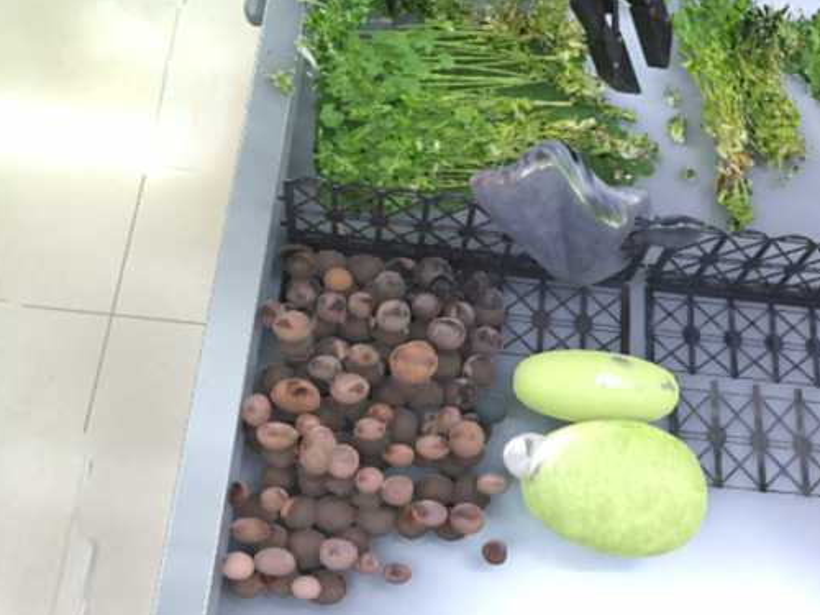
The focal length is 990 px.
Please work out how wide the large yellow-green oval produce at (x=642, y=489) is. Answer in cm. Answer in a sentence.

I'd put it at 15.7 cm.

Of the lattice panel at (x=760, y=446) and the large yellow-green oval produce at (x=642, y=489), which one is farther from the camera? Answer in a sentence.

That's the lattice panel.

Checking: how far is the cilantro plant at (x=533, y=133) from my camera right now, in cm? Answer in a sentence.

That's 102.8 cm.

